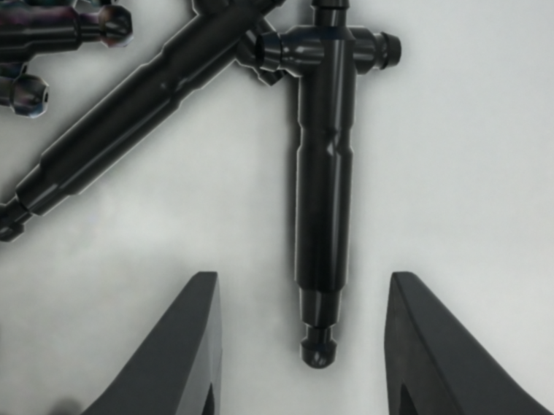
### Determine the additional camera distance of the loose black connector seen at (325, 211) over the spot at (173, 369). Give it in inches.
1.4

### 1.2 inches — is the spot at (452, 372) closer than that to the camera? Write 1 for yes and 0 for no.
0

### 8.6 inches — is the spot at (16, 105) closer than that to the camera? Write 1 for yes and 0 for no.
1

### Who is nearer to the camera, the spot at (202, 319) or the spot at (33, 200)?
spot at (202, 319)

